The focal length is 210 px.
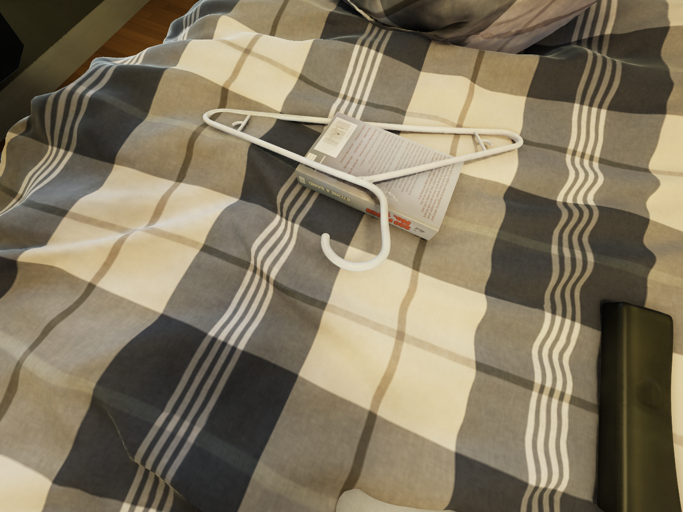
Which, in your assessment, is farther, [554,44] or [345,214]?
[554,44]

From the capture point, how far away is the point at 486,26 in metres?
0.29

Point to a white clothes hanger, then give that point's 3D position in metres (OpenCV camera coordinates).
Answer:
(326, 246), at (-0.011, -0.007, 0.165)

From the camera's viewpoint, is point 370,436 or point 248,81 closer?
point 370,436

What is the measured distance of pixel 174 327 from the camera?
0.21 m

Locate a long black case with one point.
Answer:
(632, 330)

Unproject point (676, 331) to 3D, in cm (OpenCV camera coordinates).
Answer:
(34.2, 7.7, 21.6)

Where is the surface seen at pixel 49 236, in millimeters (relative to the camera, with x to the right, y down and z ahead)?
(-311, -21, 225)

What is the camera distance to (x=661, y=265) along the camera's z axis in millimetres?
229

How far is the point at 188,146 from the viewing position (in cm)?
26.6

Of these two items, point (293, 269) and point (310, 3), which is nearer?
point (293, 269)

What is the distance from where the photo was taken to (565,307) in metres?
0.23

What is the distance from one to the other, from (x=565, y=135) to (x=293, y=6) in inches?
17.05

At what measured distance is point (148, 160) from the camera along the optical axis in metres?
0.26

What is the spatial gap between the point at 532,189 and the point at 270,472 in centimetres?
41.2

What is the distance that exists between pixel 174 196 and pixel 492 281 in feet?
1.25

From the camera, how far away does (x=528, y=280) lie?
22.8 cm

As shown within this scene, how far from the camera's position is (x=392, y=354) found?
0.20 metres

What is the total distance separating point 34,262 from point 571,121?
2.170 feet
